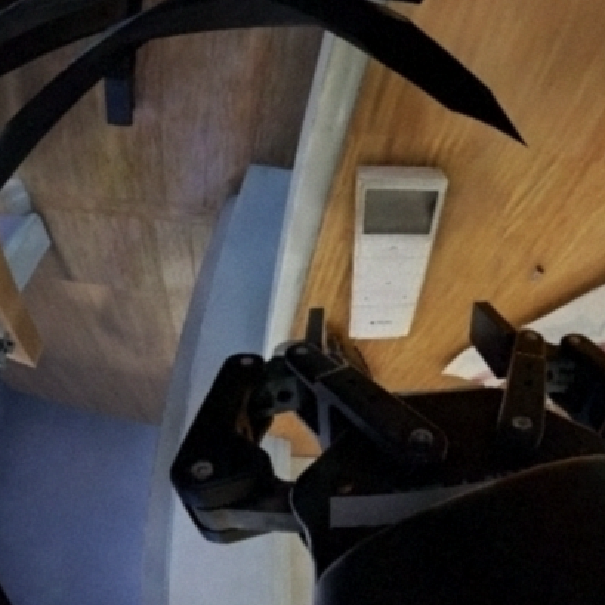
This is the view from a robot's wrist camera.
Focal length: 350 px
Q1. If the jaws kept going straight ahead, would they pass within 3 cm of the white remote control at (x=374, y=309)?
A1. yep

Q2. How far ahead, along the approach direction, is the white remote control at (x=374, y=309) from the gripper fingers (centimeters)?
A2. 4.8 cm

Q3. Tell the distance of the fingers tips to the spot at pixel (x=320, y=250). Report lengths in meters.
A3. 0.062 m

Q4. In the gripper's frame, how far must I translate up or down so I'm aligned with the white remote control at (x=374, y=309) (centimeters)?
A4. down by 1.9 cm

